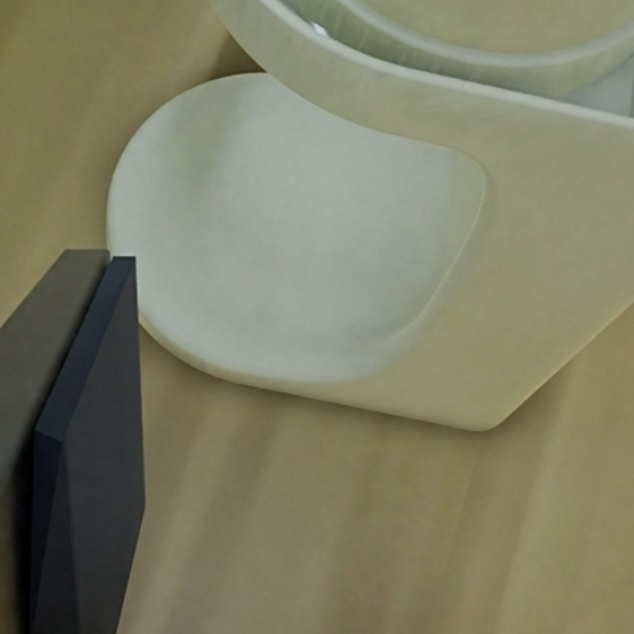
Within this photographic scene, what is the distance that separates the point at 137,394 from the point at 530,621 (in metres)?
0.305

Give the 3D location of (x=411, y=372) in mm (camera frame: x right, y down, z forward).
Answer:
(26, 15, 382)

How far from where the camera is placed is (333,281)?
1.368ft

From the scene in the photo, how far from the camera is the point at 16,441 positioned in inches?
3.23

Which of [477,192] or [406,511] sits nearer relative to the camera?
[477,192]

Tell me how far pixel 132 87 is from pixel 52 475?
37.5 cm

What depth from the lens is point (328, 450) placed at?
0.413m

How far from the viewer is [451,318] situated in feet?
1.121

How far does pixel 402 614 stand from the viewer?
39.9 centimetres

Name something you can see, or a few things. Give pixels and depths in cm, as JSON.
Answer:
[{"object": "cream cup dispenser", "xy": [556, 209], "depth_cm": 28.0}]

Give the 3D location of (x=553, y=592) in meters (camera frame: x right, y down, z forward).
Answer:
(0.069, 0.081, 0.408)

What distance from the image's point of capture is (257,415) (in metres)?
0.413

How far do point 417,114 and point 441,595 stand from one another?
190mm

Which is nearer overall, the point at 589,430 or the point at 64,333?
the point at 64,333

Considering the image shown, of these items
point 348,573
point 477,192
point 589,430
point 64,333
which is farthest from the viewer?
point 589,430

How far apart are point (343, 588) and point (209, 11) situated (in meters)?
0.194

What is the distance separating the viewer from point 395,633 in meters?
0.397

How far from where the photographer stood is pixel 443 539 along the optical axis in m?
0.408
